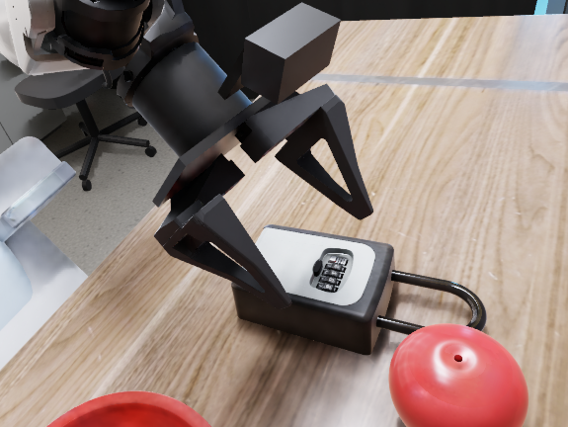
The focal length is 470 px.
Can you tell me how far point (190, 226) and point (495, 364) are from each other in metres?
0.19

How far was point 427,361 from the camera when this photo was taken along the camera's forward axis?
0.29m

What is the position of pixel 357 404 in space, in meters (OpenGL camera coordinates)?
(0.047, -0.137, -0.353)

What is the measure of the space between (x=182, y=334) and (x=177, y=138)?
21.0 cm

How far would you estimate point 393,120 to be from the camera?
0.63 meters

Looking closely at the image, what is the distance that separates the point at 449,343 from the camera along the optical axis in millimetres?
301

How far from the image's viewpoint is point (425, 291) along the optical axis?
0.42 m

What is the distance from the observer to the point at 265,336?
1.324ft

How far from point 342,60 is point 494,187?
36.9cm

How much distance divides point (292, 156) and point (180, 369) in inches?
7.92

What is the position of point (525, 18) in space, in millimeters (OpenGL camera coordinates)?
(349, 296, -786)

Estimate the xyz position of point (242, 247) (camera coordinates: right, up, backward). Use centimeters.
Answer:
(-2.5, -1.8, -24.8)

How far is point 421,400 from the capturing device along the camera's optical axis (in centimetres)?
28.8

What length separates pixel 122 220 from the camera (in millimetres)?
1950

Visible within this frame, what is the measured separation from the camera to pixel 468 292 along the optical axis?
388 millimetres

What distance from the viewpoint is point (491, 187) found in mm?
510
